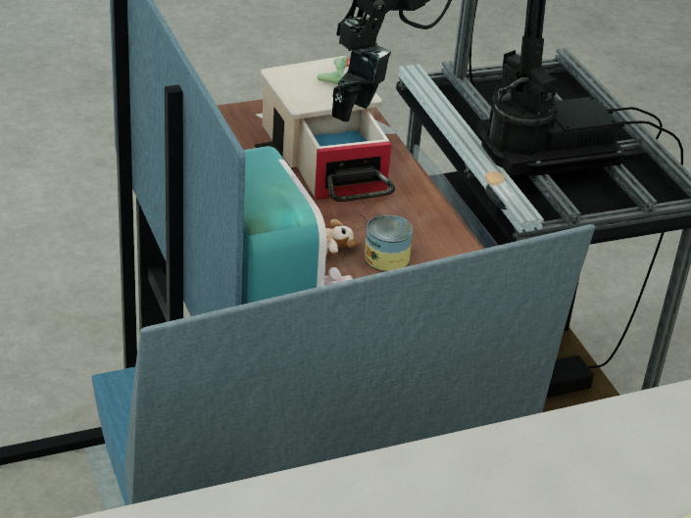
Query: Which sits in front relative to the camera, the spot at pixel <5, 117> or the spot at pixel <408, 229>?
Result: The spot at pixel <408, 229>.
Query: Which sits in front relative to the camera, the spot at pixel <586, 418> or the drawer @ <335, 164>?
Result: The spot at pixel <586, 418>.
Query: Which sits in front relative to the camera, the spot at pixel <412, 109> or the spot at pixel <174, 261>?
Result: The spot at pixel <174, 261>.
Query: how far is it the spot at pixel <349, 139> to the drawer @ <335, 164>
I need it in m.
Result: It's about 0.11 m.
